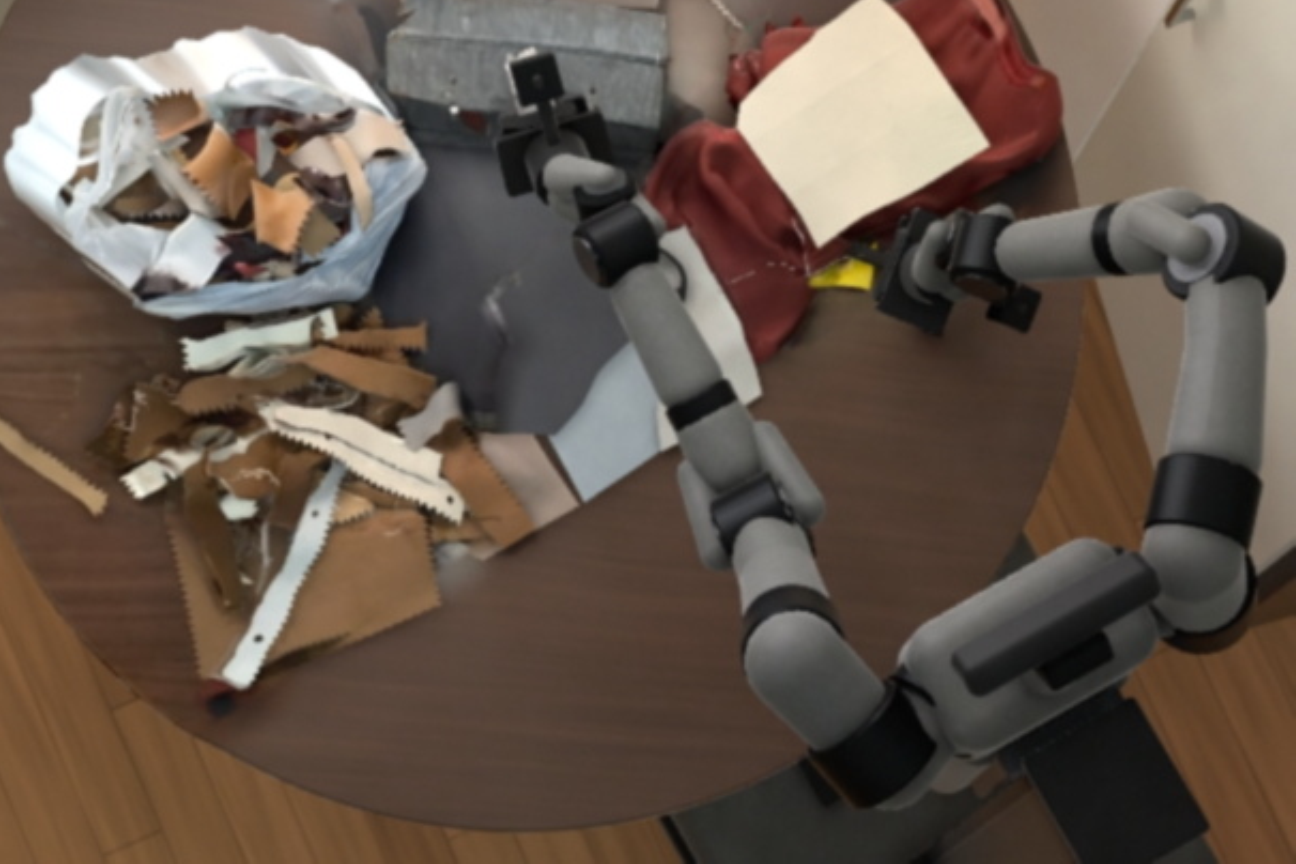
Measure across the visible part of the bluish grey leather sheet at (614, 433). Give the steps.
True span ≈ 8.2 cm
Opposite edges: (588, 394), (637, 466)
Span in the image = √((637 - 588)² + (466 - 394)²) = 87 px
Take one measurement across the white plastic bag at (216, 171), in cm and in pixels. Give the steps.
True span ≈ 25.4 cm
Opposite edges: (199, 41), (235, 314)
Span in the image = √((235 - 199)² + (314 - 41)²) = 275 px
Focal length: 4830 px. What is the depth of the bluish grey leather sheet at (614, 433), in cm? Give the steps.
Distance from the camera = focal length × true span / span in the image = 4830 × 8.2 / 87 = 455.2 cm
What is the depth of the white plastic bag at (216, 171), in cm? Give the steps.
Distance from the camera = focal length × true span / span in the image = 4830 × 25.4 / 275 = 446.1 cm
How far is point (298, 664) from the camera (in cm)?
445.9
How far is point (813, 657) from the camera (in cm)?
394.8
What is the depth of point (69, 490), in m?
4.488
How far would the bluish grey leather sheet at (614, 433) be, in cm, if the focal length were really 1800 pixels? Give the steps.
Distance from the camera = focal length × true span / span in the image = 1800 × 8.2 / 87 = 169.7 cm
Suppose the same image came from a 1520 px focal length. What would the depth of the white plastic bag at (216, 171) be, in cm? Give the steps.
Distance from the camera = focal length × true span / span in the image = 1520 × 25.4 / 275 = 140.4 cm
